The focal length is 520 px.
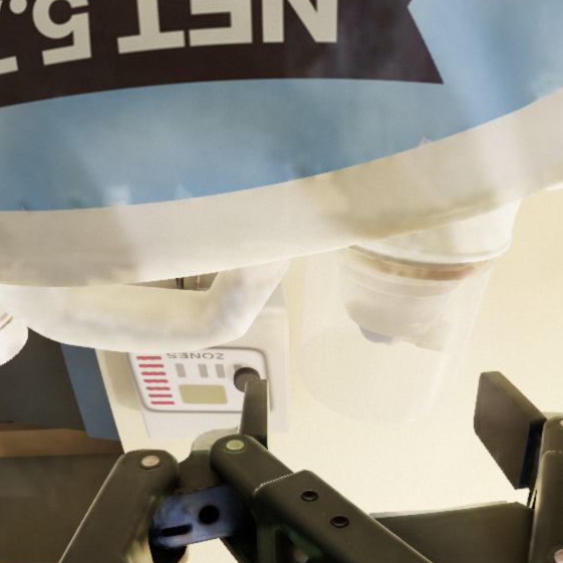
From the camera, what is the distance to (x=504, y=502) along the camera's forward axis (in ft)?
0.301

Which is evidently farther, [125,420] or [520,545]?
[125,420]

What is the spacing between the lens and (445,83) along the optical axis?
71 millimetres

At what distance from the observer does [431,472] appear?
82.4 centimetres

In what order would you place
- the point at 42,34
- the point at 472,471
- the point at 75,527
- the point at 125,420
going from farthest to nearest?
the point at 75,527, the point at 472,471, the point at 125,420, the point at 42,34

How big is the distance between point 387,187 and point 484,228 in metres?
0.064

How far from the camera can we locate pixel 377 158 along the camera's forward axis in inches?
3.03

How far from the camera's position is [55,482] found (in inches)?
64.62

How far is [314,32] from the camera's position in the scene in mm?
67

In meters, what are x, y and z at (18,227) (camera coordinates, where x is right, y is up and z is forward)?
(-0.045, 0.011, 0.083)

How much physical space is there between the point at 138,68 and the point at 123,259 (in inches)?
1.28

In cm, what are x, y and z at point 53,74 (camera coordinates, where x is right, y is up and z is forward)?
(-3.3, 3.1, 6.9)

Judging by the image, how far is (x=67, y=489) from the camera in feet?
5.305

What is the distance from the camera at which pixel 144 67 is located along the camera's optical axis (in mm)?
69

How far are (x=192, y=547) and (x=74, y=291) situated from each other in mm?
848

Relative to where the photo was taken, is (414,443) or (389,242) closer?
(389,242)

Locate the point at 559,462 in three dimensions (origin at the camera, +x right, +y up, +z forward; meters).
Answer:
(0.056, -0.034, 0.090)

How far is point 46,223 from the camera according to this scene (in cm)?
8.2

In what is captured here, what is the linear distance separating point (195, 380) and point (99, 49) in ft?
1.869

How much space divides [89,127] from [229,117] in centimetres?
2.1

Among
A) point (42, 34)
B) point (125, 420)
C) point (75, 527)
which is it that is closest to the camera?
point (42, 34)

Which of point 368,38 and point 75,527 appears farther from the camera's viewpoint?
point 75,527
